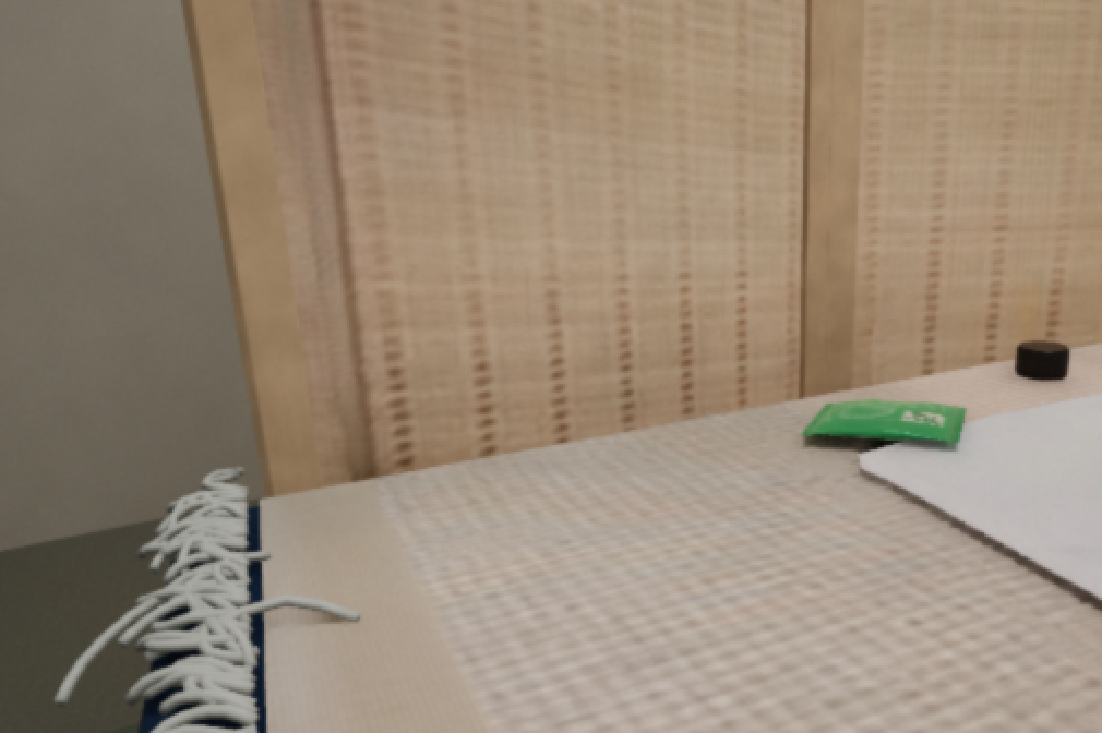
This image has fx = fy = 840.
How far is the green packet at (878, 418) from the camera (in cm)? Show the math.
Real span ~ 8.8 cm
Opposite edges: (816, 416), (962, 423)
Apparent span = sqrt((962 - 816)**2 + (423 - 416)**2) = 146 px
Depth = focal length * real span / apparent span = 840 * 8.8 / 146 = 50.6 cm
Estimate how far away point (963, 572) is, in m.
0.362
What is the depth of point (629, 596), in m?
0.355
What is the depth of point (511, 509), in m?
0.446
